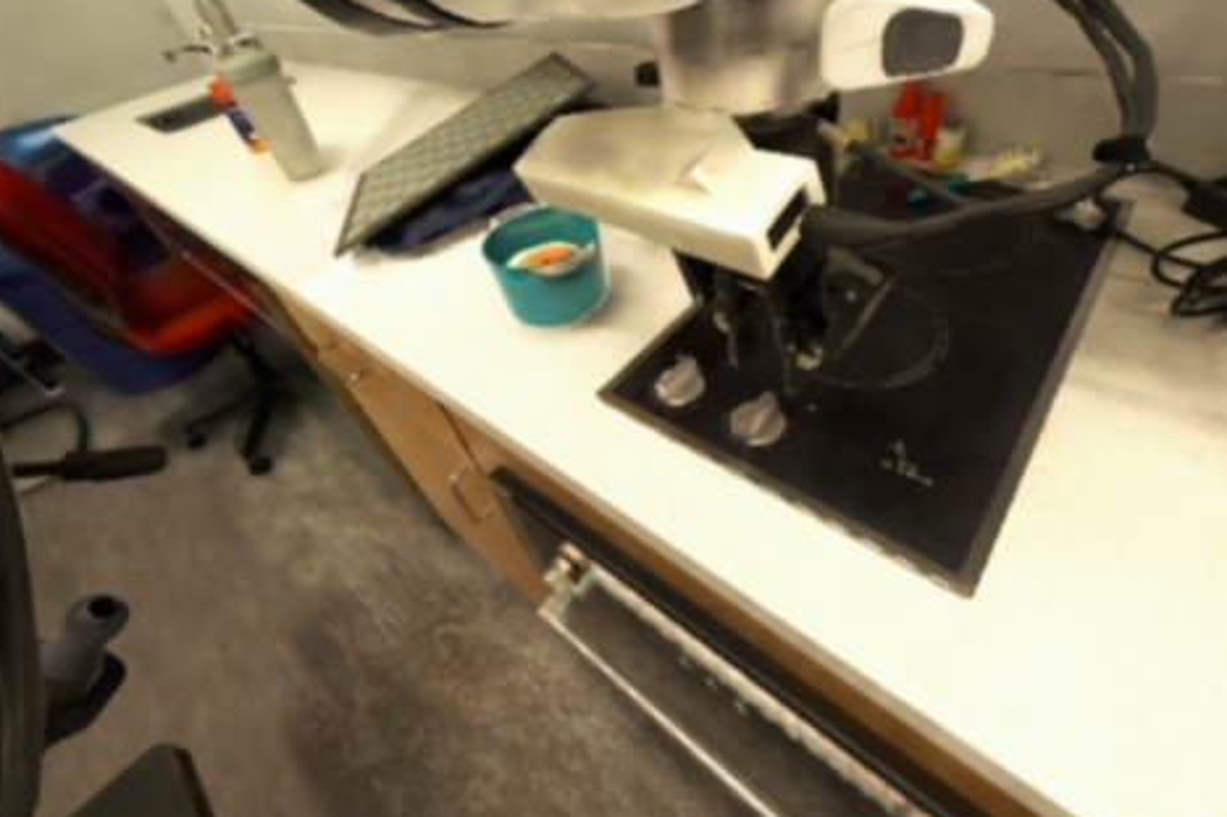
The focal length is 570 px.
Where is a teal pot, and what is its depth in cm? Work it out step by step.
Pixel: (555, 295)
Edge pixels: (491, 275), (604, 253)
Span in pixels = √((604 - 491)² + (275 - 253)²) = 115 px
True span ≈ 10.7 cm
Distance = focal length · true span / span in pixels = 570 · 10.7 / 115 = 53.0 cm
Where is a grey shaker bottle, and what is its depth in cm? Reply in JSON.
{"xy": [306, 158], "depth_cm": 96.9}
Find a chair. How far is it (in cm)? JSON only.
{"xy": [90, 285], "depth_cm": 128.9}
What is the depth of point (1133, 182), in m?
0.603
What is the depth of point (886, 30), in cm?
21.0
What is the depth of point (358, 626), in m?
1.302
